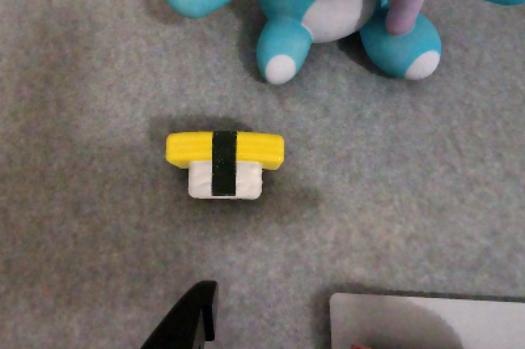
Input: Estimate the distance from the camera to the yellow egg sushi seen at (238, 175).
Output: Looks like 9.4 cm.
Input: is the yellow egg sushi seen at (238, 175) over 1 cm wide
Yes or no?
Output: Yes.
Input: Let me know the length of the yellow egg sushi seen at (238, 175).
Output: I'd say 4.0 cm.
